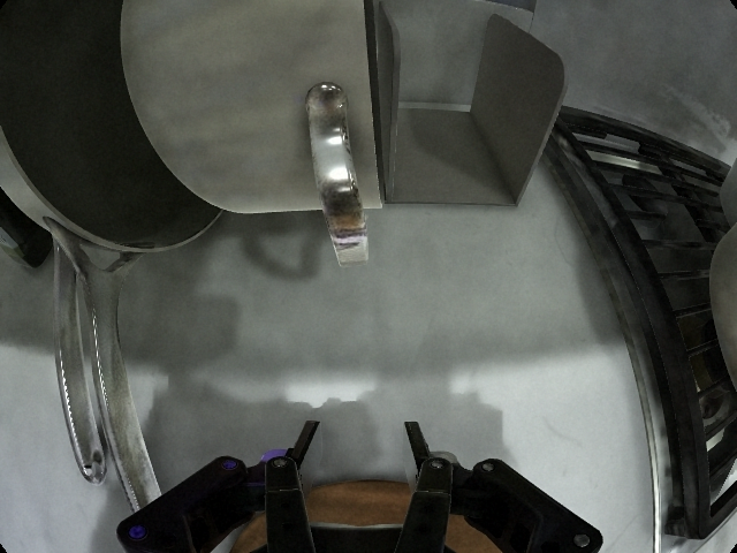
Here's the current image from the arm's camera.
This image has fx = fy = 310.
**What is the depth gap between the gripper fingertips and the grey pan rack at (530, 73), along the approach direction only in inches?**
2.4in

**Find the gripper displacement, left-right and up-down in the camera view, that aligns it with the hob grate at (572, 152). (in inches)**
8.7in right / 8.2in up

**Give the horizontal offset in the image from the fingertips to the grey pan rack at (530, 73). (in inches)**
5.5in right

**How far is point (465, 338) from the end effector fingertips in inches?**
4.0in

